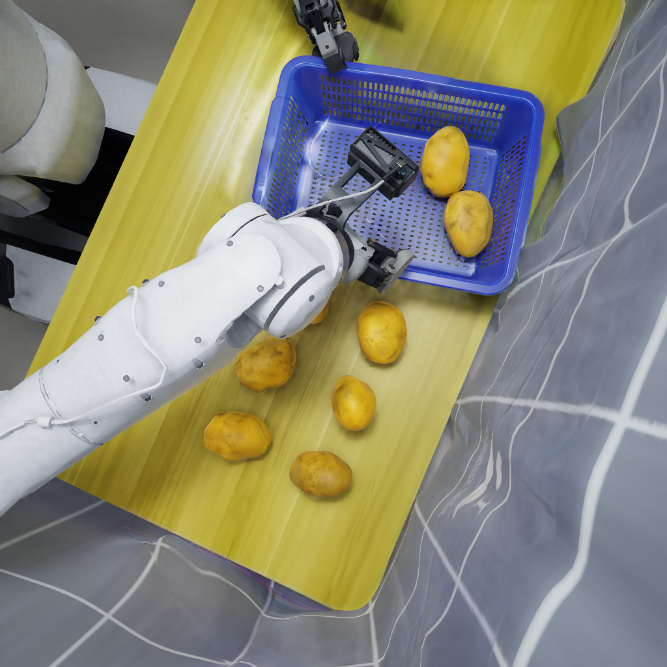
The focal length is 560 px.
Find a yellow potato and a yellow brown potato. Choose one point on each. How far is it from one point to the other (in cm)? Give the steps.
Yellow potato: pixel (374, 322), depth ≈ 74.4 cm
Yellow brown potato: pixel (322, 468), depth ≈ 72.8 cm
Gap in the image plane ≈ 20.3 cm
Depth gap = 74.4 - 72.8 = 1.6 cm
Total distance = sqrt(gap in the image plane^2 + depth gap^2) = sqrt(20.3^2 + 1.6^2) = 20.4 cm
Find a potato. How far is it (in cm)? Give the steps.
Pixel: (454, 156)
Edges: (439, 197), (450, 125)
Apparent size = sqrt((450 - 439)^2 + (197 - 125)^2) = 73 px
True size ≈ 9.5 cm
Depth = focal length * true size / apparent size = 560 * 9.5 / 73 = 72.9 cm
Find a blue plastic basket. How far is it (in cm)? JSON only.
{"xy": [524, 114], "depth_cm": 71.7}
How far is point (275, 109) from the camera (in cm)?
72.2
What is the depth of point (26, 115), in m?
0.670
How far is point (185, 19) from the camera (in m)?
1.647
